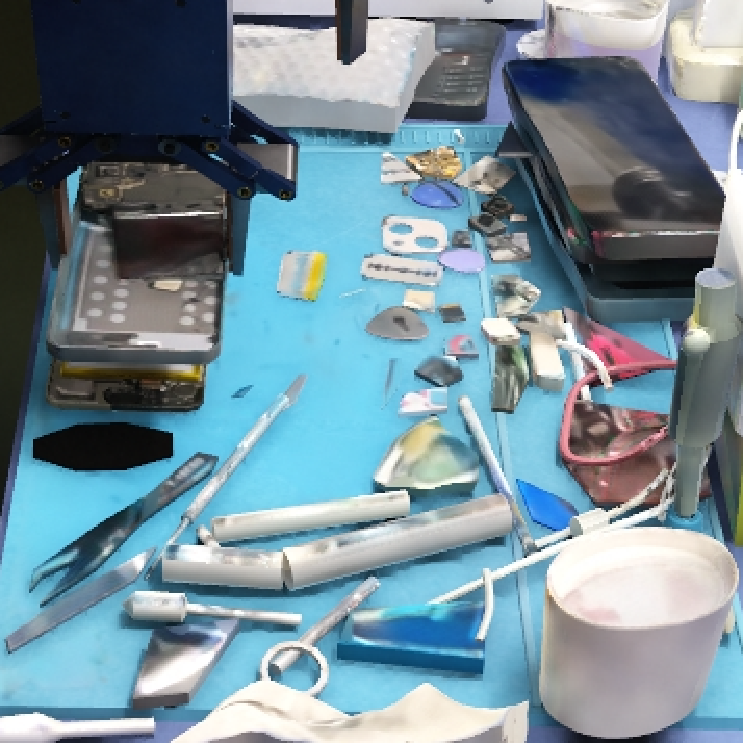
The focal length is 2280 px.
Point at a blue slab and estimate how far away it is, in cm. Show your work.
Position in the image: (388, 639)
Edge pixels: (339, 637), (474, 637)
Size in the image = 474 − 339 = 135 px
Actual size ≈ 5.5 cm
Depth = focal length × actual size ÷ size in the image = 2280 × 5.5 ÷ 135 = 92.9 cm
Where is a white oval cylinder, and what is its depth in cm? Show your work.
Position in the image: (631, 633)
Edge pixels: (630, 736), (645, 526)
Size in the image = √((645 − 630)² + (736 − 526)²) = 211 px
Actual size ≈ 8.3 cm
Depth = focal length × actual size ÷ size in the image = 2280 × 8.3 ÷ 211 = 89.7 cm
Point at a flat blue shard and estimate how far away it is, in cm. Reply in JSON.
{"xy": [552, 519], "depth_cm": 99.7}
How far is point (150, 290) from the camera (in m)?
1.054
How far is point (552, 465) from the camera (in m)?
1.034
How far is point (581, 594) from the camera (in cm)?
88.4
